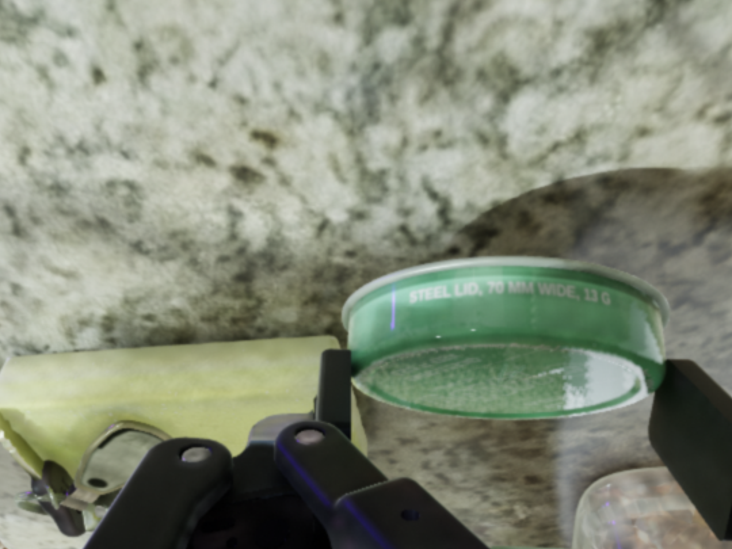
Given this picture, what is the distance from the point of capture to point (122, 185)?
6.87 inches

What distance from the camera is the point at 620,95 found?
6.02 inches

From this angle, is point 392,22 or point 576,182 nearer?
point 392,22

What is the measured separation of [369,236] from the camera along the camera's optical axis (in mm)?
186

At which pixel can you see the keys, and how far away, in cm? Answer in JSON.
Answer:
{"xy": [73, 517], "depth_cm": 23.7}

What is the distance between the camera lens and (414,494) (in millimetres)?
94

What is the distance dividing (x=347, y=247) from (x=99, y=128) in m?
0.07

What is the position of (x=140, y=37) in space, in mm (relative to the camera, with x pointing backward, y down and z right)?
(-145, -49, -47)

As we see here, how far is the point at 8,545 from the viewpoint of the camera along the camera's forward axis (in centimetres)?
36.1

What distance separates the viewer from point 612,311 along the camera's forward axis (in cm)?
13.6

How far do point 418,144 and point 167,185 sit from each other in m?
0.06

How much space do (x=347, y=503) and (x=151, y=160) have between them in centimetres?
10.8

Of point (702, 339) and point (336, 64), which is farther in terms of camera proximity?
point (702, 339)

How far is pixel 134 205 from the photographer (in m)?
0.18

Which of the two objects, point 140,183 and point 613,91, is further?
point 140,183

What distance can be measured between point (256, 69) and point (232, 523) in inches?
3.64

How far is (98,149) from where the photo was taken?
0.546 feet

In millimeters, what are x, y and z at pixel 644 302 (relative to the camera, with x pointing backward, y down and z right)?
(-143, 6, 56)
